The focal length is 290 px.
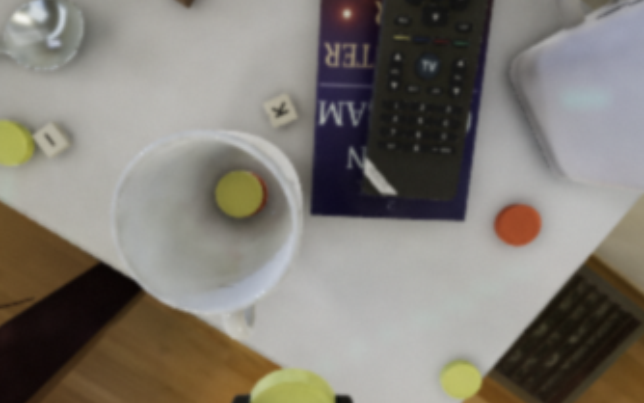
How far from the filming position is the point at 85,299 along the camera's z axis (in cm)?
54.0

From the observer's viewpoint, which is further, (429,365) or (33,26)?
(429,365)

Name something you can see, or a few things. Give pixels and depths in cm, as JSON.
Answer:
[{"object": "white mug", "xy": [166, 186], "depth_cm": 16.1}, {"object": "metal utensil", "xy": [37, 31], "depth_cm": 18.2}]

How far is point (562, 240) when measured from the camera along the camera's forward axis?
249 mm

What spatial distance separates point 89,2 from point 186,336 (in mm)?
974

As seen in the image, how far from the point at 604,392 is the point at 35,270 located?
6.050 feet

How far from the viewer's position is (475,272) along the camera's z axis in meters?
0.25

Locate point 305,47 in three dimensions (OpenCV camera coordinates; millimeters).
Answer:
(-14, -111, 202)

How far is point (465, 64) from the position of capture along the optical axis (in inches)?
6.29

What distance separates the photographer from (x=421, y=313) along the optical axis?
0.26m

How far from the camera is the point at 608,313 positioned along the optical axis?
102.5cm

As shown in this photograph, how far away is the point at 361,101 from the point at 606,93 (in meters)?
0.12

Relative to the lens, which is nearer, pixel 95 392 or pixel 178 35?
pixel 178 35

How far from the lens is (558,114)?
193 mm

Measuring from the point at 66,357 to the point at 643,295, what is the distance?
1.48 m

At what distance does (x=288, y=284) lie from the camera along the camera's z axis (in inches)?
9.51

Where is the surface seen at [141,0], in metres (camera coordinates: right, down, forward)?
(-0.128, -0.141, 0.186)
